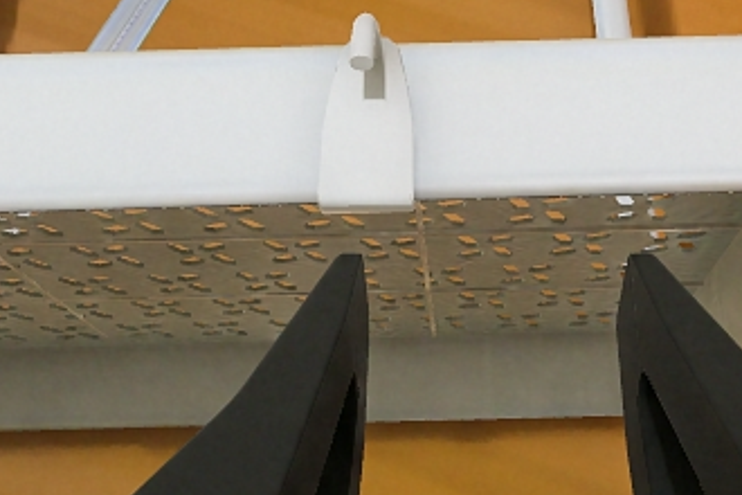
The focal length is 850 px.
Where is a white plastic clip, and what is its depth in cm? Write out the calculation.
Position in the image: (372, 142)
Edges: (366, 13), (366, 213)
Apparent span = 213 - 13 = 200 px
True span ≈ 3.6 cm
Distance from the camera = focal length * true span / apparent span = 850 * 3.6 / 200 = 15.3 cm
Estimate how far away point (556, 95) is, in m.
0.162
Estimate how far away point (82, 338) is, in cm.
32.4
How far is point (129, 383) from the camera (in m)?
0.327
